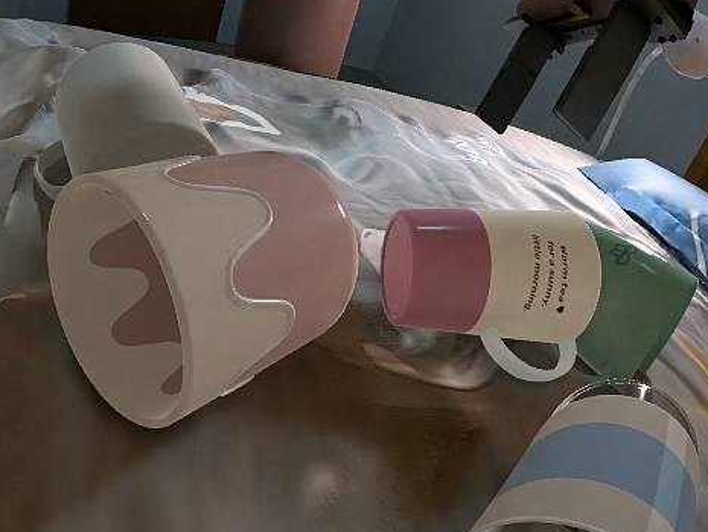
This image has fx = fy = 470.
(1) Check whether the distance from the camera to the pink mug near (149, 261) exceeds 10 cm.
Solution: yes
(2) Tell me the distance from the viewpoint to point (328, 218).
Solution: I'd estimate 16.3 cm.
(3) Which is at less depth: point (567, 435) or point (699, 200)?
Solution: Point (567, 435) is closer.
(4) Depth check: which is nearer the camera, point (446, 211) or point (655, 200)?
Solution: Point (446, 211) is the nearer one.
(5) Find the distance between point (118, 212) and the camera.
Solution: Looks like 16.0 cm.
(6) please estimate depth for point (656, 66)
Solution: I'd estimate 107.6 cm.
